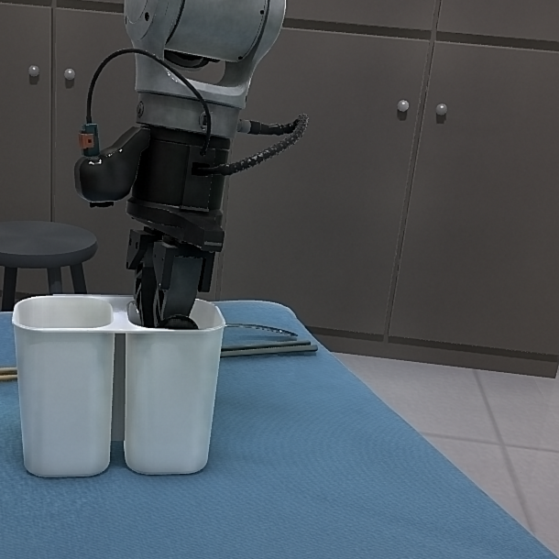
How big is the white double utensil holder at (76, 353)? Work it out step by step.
Actual size ~ 14.8 cm
Opposite edges: (18, 385), (216, 385)
Size in the image = 216 - 18 = 198 px
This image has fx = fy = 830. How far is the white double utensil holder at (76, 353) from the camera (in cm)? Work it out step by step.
Depth = focal length * actual size / size in the image = 830 * 14.8 / 198 = 62.0 cm
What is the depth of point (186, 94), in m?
0.577
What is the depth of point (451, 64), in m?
2.001
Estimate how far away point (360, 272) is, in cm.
220.6
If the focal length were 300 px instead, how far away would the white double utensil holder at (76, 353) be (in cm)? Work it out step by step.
Depth = focal length * actual size / size in the image = 300 * 14.8 / 198 = 22.4 cm
